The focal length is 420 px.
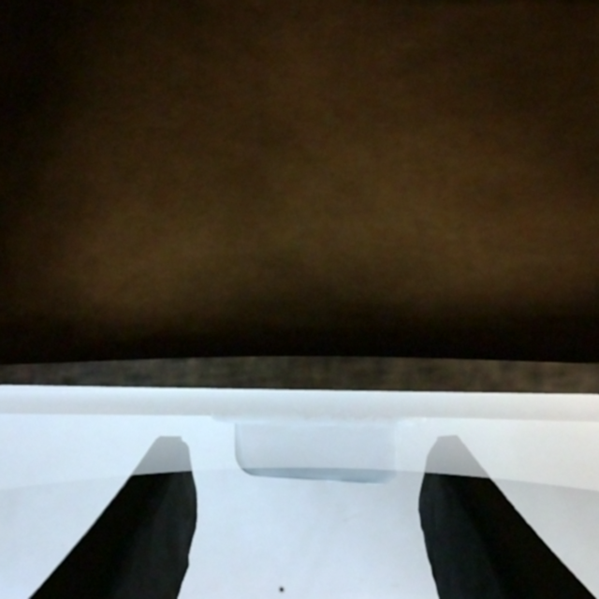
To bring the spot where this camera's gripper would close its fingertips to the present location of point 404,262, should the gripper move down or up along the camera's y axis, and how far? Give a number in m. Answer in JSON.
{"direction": "up", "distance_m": 0.045}

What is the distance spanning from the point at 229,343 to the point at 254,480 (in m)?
0.177

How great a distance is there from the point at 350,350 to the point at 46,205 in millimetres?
83

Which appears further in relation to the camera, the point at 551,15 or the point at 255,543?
the point at 255,543

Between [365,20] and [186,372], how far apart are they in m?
0.088

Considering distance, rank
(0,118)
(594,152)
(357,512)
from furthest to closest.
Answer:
(357,512)
(0,118)
(594,152)

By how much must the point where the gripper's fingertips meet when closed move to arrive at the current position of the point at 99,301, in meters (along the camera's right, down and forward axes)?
(-0.048, -0.036, 0.006)

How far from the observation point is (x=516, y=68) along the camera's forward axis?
0.087 m

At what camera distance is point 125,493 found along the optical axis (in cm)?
7.0

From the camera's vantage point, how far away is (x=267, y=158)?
94 millimetres

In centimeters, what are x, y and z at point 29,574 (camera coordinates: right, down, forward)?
(-16.5, 16.8, 25.4)

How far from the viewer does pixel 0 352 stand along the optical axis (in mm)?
99

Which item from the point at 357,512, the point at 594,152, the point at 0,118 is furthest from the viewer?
the point at 357,512

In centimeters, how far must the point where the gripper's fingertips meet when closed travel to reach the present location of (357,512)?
15.9

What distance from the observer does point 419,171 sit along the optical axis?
0.287 feet

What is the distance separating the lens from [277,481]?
23.6cm

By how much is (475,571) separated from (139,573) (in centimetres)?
5.2

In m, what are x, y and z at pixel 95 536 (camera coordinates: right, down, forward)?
(-0.030, 0.035, 0.062)

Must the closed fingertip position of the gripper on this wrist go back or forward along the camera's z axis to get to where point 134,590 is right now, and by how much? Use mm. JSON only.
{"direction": "back", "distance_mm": 30}

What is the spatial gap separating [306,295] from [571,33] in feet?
0.253

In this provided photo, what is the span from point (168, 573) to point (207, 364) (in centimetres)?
4.0

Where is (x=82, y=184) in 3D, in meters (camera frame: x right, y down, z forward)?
(-0.053, -0.028, 0.102)

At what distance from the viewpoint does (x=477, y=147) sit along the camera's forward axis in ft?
0.282

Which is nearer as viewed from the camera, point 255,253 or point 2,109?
point 255,253

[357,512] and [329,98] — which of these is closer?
[329,98]

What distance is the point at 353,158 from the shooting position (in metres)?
0.091

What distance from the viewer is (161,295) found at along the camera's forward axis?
0.094 metres
